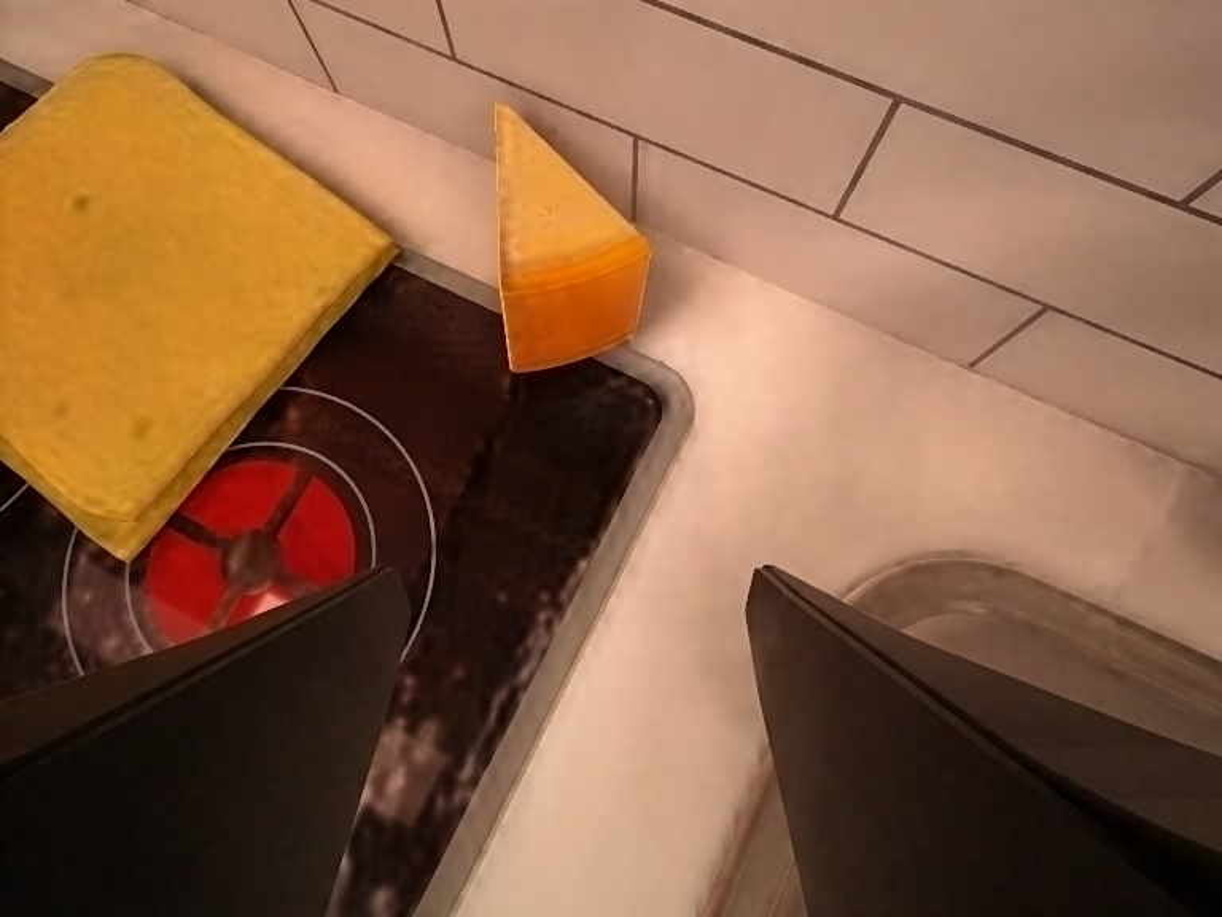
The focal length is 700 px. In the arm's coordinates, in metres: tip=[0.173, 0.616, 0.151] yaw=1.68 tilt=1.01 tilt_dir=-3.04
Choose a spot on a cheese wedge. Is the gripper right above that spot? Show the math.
Cheese wedge: at (552, 225)
Where the gripper would land: (588, 603)
Gap right in the picture ≈ -0.007 m
Gap up in the picture ≈ 0.081 m
Picture right, in the arm's axes = (cos(yaw), sin(yaw)) = (cos(1.68), sin(1.68)) = (-0.109, 0.994)
Picture up, in the arm's axes = (-sin(yaw), cos(yaw)) = (-0.994, -0.109)
Move = gap right · picture right + gap up · picture up = -0.007 · (-0.109, 0.994) + 0.081 · (-0.994, -0.109) = (-0.080, -0.016) m
New position = tip + move = (0.173, 0.616) + (-0.080, -0.016) = (0.093, 0.600) m
Length of the move = √((-0.080)² + (-0.016)²) = 0.082 m
Lined up (within 0.02 m)? 0.082 ≥ 0.02, so no
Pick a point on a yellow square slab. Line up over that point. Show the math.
Yellow square slab: at (221, 253)
Where the gripper would land: (588, 603)
Gap right in the picture ≈ -0.097 m
Gap up in the picture ≈ 0.090 m
Picture right, in the arm's axes = (cos(yaw), sin(yaw)) = (cos(1.68), sin(1.68)) = (-0.109, 0.994)
Picture up, in the arm's axes = (-sin(yaw), cos(yaw)) = (-0.994, -0.109)
Move = gap right · picture right + gap up · picture up = -0.097 · (-0.109, 0.994) + 0.090 · (-0.994, -0.109) = (-0.079, -0.106) m
New position = tip + move = (0.173, 0.616) + (-0.079, -0.106) = (0.094, 0.510) m
Length of the move = √((-0.079)² + (-0.106)²) = 0.132 m
Lined up already (within 0.02 m)? 0.132 ≥ 0.02, so no
